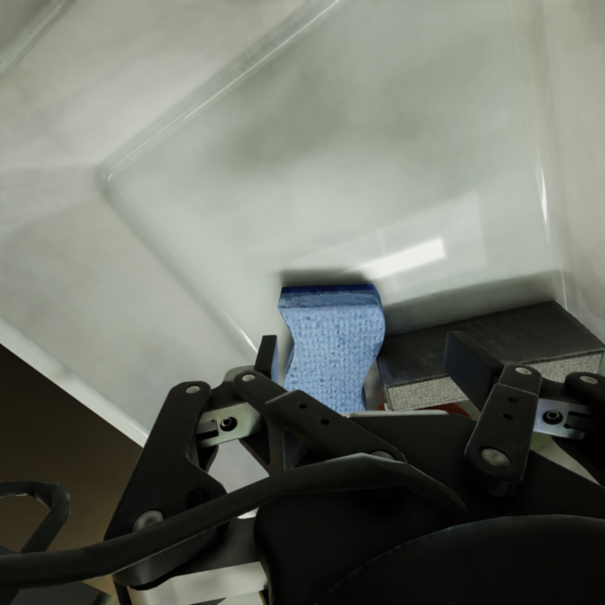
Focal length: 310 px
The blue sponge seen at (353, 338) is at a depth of 21.2 cm.
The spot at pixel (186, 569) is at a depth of 6.3 cm.
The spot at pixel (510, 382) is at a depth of 10.7 cm.
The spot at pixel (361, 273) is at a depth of 21.1 cm.
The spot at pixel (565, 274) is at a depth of 20.1 cm.
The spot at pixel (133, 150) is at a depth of 17.4 cm.
